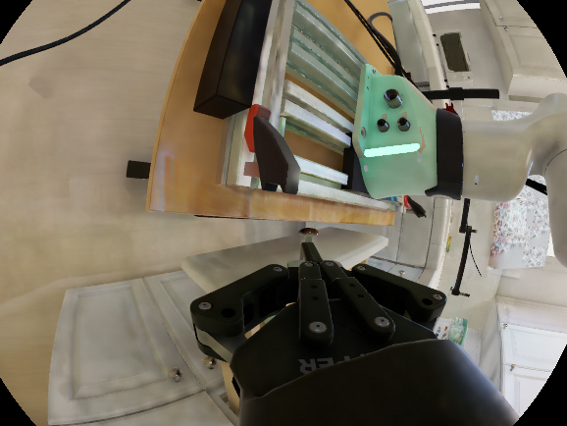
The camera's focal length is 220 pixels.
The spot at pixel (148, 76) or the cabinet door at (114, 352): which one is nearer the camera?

The cabinet door at (114, 352) sits closer.

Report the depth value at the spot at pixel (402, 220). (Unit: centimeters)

About 96.7 centimeters.

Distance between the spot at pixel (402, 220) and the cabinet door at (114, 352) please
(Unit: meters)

Looks like 1.191 meters.

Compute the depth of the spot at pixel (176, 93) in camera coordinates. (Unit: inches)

The depth is 6.0 inches.

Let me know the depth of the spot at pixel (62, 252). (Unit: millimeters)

Depth: 560 millimeters.

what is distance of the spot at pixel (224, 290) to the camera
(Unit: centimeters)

I'd say 9.4 centimeters.

